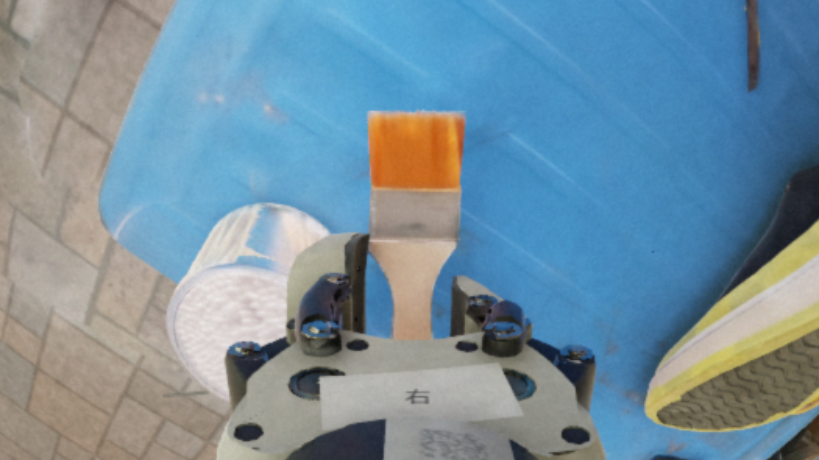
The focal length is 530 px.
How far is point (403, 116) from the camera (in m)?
0.17
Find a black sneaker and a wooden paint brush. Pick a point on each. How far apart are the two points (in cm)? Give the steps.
Black sneaker: pixel (782, 345), depth ~ 22.6 cm
Wooden paint brush: pixel (415, 262), depth ~ 19.5 cm
Gap across the image ~ 20.1 cm
Depth gap = 22.6 - 19.5 = 3.1 cm
Straight-line distance = sqrt(gap across the image**2 + depth gap**2) = sqrt(20.1**2 + 3.1**2) = 20.3 cm
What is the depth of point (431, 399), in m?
0.10
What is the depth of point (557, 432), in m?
0.09
